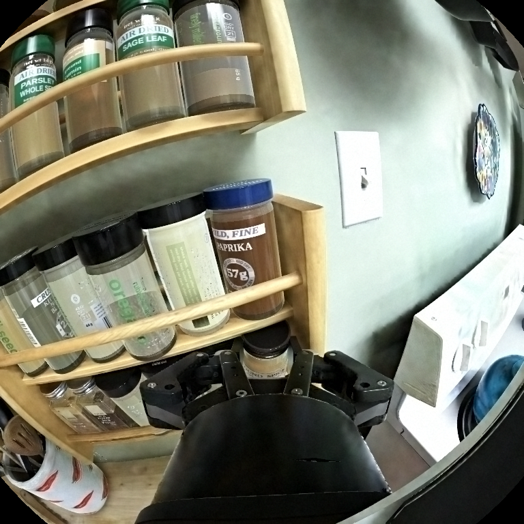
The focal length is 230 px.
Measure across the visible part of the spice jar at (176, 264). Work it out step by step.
True size ~ 4.4 cm
Edge pixels: (156, 270), (214, 253)
Apparent size = sqrt((214 - 156)**2 + (270 - 253)**2) = 60 px
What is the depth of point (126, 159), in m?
0.164
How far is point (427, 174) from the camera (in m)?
0.294
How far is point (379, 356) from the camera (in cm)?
43.1
